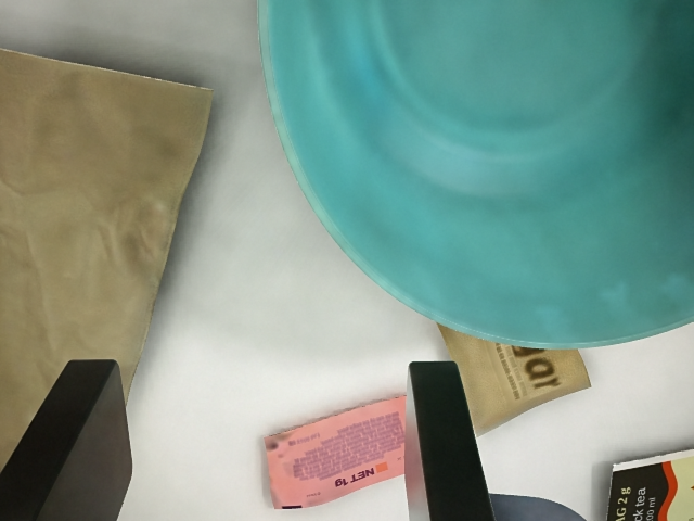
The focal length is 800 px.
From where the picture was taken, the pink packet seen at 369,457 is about 29 cm away.
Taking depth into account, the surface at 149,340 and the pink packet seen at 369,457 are 9 cm apart.
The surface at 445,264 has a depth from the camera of 23 cm.
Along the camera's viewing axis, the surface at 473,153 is 25 cm out.
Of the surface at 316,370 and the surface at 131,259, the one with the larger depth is the surface at 316,370.
